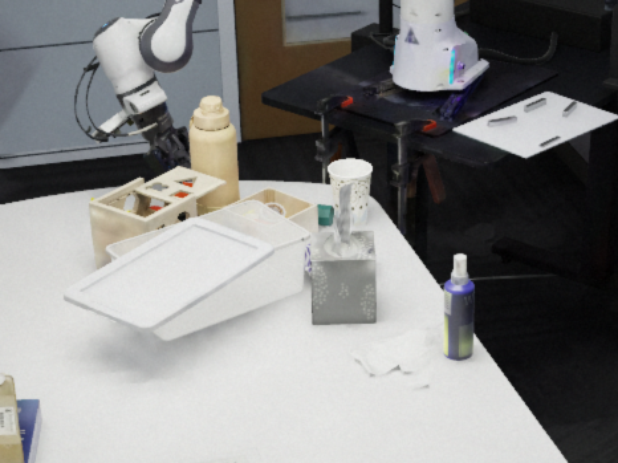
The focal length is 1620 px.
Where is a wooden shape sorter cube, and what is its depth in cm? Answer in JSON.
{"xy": [113, 212], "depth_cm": 293.7}
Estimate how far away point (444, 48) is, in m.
3.30
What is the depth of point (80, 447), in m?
2.51
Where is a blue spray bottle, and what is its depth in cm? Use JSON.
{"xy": [452, 332], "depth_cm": 271.8}
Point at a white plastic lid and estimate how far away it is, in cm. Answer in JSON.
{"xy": [195, 246], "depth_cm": 285.1}
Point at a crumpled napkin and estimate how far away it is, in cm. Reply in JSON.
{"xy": [406, 354], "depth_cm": 274.2}
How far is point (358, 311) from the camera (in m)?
2.84
